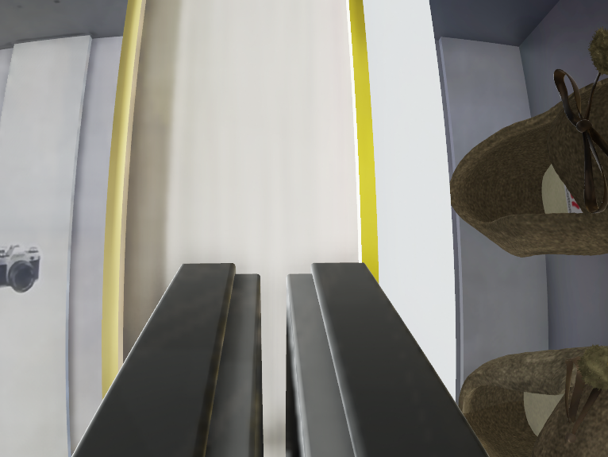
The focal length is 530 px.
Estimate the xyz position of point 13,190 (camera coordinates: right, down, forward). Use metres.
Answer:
(-0.221, -0.033, 0.360)

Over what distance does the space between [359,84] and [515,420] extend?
0.331 metres

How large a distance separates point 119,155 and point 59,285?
0.315 metres

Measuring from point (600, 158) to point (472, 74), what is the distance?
22.2cm

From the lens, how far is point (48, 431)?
1.080 feet

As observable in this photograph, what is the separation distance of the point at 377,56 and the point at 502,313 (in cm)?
32.5

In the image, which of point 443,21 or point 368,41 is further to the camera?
point 443,21

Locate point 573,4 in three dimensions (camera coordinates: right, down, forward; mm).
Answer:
(193, -163, 323)

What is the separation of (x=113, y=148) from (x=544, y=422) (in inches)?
13.02

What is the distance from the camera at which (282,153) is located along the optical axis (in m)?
0.081

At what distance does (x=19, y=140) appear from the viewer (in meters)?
0.368

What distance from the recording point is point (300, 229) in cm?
7.9

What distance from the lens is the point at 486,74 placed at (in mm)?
407

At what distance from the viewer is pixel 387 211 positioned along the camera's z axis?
0.274 feet

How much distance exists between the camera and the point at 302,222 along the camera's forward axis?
7.9 centimetres

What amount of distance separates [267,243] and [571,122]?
7.67 inches

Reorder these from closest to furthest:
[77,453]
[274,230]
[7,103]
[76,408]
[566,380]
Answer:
[77,453], [274,230], [566,380], [76,408], [7,103]

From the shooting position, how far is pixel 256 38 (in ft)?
0.277

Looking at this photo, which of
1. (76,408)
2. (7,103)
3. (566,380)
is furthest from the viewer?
(7,103)

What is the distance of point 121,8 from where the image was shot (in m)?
0.357

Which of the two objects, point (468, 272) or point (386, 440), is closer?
point (386, 440)

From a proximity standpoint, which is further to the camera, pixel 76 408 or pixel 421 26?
pixel 76 408

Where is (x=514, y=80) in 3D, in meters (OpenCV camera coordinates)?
(0.177, -0.126, 0.408)
